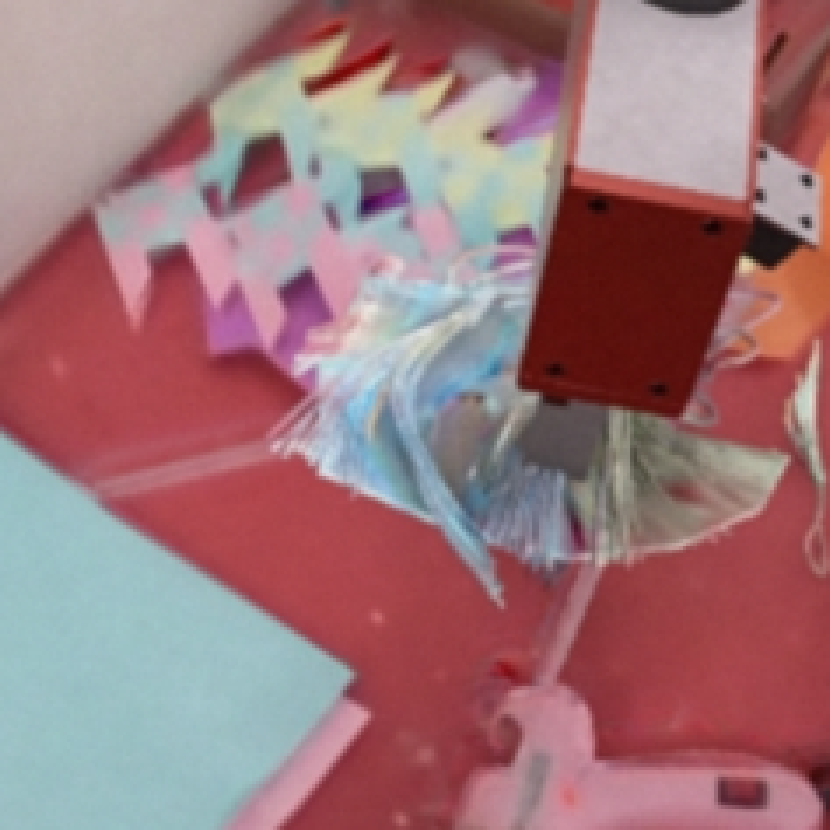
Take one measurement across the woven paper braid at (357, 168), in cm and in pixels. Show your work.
Actual span ≈ 18.6 cm
Edges: (112, 267), (528, 100)
Span in pixels = √((528 - 112)² + (267 - 100)²) = 448 px
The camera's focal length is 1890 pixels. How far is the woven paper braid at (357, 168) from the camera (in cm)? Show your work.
Distance = focal length × actual span / span in pixels = 1890 × 18.6 / 448 = 78.5 cm
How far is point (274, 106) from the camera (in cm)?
81.3
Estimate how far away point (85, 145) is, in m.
0.77
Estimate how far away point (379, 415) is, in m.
0.59
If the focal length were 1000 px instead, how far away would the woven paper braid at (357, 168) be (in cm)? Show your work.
Distance = focal length × actual span / span in pixels = 1000 × 18.6 / 448 = 41.5 cm
